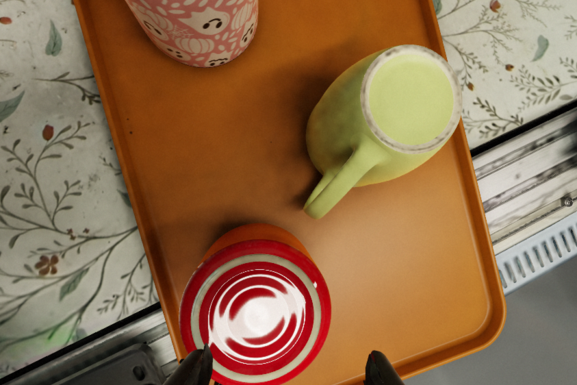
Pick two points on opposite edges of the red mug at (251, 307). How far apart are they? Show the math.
Real span ≈ 9.0 cm
Opposite edges: (215, 241), (290, 380)
Span in the image = √((290 - 215)² + (380 - 241)²) = 158 px
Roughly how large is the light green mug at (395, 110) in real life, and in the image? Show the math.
Real span ≈ 11.3 cm
Opposite edges: (309, 155), (457, 78)
Span in the image = √((457 - 309)² + (155 - 78)²) = 167 px
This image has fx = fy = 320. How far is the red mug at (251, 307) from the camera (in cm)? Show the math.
Depth = focal length × real span / span in the image = 320 × 9.0 / 158 = 18.2 cm
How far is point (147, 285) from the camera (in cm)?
25.2
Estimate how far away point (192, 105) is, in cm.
25.3
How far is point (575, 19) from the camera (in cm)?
31.3
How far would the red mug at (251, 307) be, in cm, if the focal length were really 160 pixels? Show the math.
Depth = focal length × real span / span in the image = 160 × 9.0 / 158 = 9.1 cm
